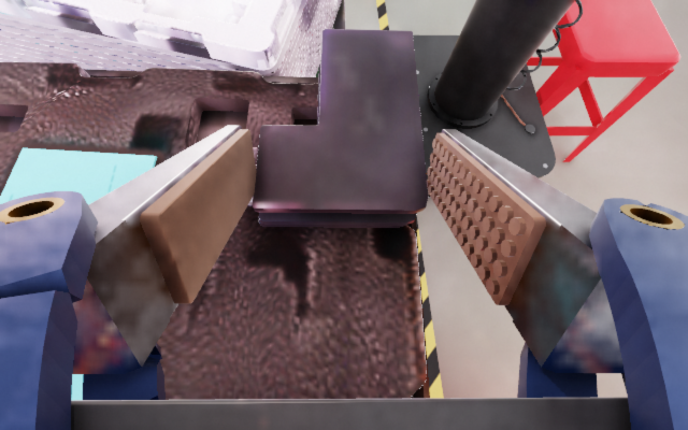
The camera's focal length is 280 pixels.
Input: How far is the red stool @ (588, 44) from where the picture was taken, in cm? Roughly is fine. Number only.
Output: 75
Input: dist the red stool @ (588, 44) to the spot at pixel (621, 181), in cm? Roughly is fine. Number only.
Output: 70
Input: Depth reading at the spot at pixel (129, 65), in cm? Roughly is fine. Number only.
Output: 21
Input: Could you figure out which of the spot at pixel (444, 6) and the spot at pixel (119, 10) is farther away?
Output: spot at pixel (444, 6)
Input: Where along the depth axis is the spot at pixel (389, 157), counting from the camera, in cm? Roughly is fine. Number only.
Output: 10
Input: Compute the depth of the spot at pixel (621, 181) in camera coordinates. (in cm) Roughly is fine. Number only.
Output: 115
